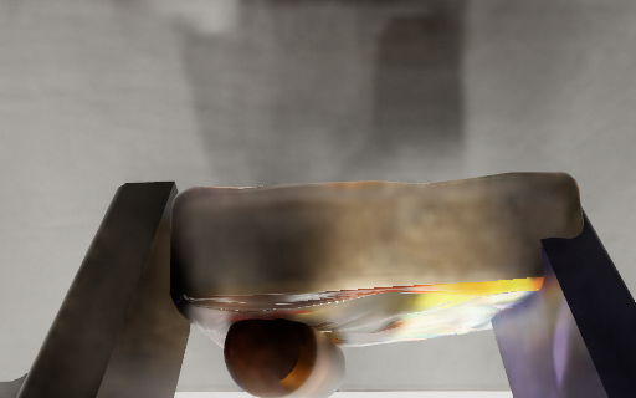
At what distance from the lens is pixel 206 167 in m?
0.123

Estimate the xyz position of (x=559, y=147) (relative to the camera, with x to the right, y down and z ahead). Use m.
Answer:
(0.041, -0.009, 0.121)

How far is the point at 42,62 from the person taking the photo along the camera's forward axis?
0.114 meters

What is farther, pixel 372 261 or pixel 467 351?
pixel 467 351

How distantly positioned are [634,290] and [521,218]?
7.8 centimetres

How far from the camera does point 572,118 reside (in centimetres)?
11.9

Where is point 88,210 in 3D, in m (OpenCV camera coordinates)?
(-0.041, 0.002, 0.128)

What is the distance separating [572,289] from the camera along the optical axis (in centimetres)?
6.5

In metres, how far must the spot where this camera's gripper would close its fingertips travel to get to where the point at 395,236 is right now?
0.018

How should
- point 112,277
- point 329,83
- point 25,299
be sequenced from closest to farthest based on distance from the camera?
point 112,277, point 329,83, point 25,299

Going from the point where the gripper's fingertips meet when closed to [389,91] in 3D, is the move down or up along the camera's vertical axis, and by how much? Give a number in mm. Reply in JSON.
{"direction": "up", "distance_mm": 24}

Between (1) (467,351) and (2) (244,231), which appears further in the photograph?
(1) (467,351)

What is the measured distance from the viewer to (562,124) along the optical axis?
0.119 metres

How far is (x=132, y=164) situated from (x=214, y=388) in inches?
2.16

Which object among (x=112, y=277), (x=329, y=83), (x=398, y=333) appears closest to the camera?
(x=112, y=277)

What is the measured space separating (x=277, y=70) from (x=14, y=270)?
6.5cm

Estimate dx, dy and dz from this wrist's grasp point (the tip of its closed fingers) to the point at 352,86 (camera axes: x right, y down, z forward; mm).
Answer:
(3, -25, 27)

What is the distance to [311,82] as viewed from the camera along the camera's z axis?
115 millimetres

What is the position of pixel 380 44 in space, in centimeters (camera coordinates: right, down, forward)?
(1.0, -2.4, 11.2)

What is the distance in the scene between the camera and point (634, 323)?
2.41 inches

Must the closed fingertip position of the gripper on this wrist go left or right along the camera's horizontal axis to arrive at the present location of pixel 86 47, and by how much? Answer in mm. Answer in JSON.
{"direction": "left", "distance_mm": 39}

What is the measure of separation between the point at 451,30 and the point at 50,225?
7.8 cm

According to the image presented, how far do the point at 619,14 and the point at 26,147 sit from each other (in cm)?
9.8

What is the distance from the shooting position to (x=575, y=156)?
0.122 m

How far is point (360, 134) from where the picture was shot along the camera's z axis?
0.120 metres

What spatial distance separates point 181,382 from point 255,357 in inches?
3.11

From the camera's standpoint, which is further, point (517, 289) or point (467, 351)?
point (467, 351)
